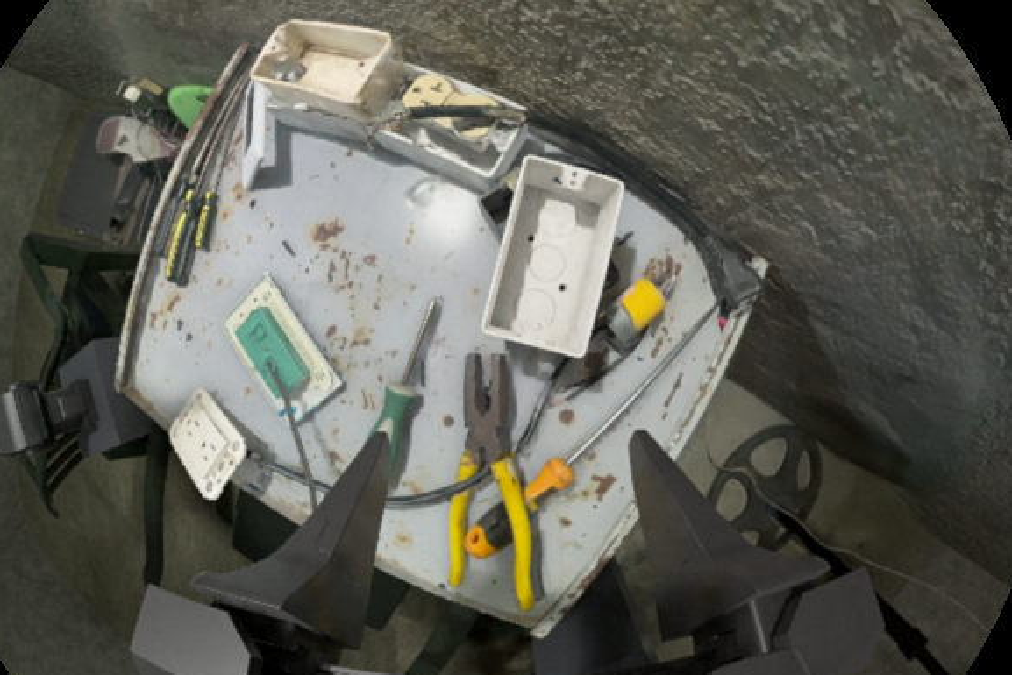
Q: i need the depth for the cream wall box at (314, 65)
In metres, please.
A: Around 0.23 m.
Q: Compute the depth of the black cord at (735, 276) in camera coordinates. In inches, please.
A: Around 10 in.
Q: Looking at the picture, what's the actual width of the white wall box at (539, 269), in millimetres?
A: Around 60 mm.
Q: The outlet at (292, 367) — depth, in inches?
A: Around 11 in.
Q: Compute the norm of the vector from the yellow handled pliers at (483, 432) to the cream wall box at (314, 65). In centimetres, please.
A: Around 32 cm.
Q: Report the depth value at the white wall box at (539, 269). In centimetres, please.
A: Around 25 cm.
